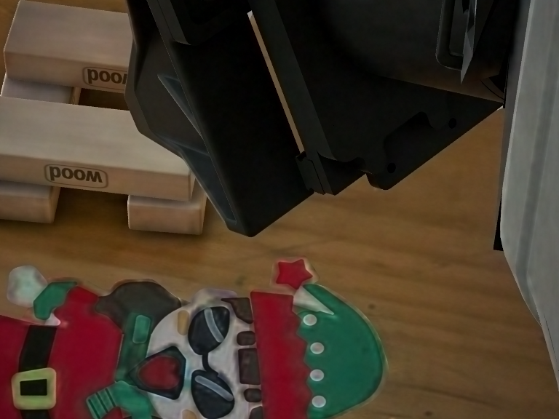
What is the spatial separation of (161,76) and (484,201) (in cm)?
21.8

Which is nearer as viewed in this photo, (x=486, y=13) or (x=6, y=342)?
(x=486, y=13)

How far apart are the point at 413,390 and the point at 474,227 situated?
2.72 inches

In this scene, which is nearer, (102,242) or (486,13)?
(486,13)

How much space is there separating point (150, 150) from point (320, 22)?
0.234 meters

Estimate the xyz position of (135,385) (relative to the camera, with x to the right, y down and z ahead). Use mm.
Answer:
(-46, 55, 642)

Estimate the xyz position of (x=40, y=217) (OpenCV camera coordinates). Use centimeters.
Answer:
(-7.9, 0.3, 67.7)

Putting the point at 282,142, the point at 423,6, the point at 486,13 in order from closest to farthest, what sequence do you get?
the point at 486,13 < the point at 423,6 < the point at 282,142

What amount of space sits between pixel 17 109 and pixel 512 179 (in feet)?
1.364

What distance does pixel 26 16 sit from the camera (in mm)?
697

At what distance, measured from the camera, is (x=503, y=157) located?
0.977ft

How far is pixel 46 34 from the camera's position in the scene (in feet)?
2.270

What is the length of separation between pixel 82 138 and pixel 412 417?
141 mm

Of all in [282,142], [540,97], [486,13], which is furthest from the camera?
[282,142]

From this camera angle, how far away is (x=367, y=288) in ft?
2.188

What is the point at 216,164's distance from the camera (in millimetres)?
457

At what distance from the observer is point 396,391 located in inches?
25.30

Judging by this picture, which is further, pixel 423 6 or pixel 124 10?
pixel 124 10

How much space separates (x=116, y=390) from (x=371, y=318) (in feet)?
0.283

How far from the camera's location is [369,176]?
46.2 centimetres

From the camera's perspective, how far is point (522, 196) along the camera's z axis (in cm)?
26.8

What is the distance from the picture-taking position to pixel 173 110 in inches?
19.86

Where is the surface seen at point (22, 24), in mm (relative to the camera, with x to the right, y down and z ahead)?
(-88, -63, 694)
